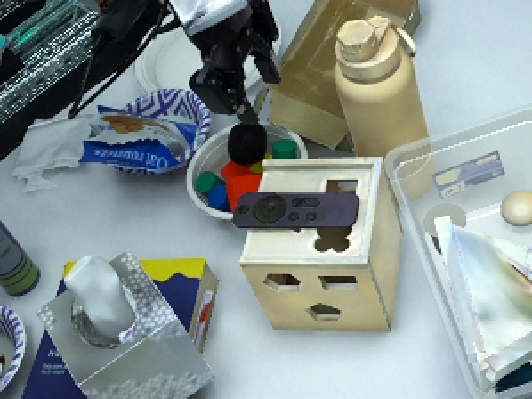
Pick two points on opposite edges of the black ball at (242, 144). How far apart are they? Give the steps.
Physical size ~ 4.8 cm
Edges: (227, 144), (266, 144)
Apparent size = 266 - 227 = 39 px
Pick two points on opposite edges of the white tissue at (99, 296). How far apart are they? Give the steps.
Physical size ~ 4.2 cm
Edges: (83, 309), (120, 282)
Apparent size = sqrt((120 - 83)**2 + (309 - 282)**2) = 46 px
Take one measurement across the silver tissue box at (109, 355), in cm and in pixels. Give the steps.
Physical size ~ 11.2 cm
Edges: (74, 379), (174, 313)
Apparent size = sqrt((174 - 74)**2 + (379 - 313)**2) = 120 px
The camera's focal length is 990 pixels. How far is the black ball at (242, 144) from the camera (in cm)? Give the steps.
Distance from the camera = focal length * physical size / apparent size = 990 * 4.8 / 39 = 121.8 cm
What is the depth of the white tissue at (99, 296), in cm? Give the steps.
Distance from the camera = focal length * physical size / apparent size = 990 * 4.2 / 46 = 90.4 cm
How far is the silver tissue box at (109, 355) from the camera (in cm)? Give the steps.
Distance from the camera = focal length * physical size / apparent size = 990 * 11.2 / 120 = 92.4 cm
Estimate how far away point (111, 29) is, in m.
0.985
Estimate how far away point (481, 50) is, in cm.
136.9
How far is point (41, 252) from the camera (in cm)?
129.6
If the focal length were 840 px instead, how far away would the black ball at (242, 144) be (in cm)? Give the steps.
Distance from the camera = focal length * physical size / apparent size = 840 * 4.8 / 39 = 103.4 cm
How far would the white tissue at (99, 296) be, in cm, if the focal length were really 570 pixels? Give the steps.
Distance from the camera = focal length * physical size / apparent size = 570 * 4.2 / 46 = 52.0 cm
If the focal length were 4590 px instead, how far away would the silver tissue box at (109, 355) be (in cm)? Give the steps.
Distance from the camera = focal length * physical size / apparent size = 4590 * 11.2 / 120 = 428.4 cm
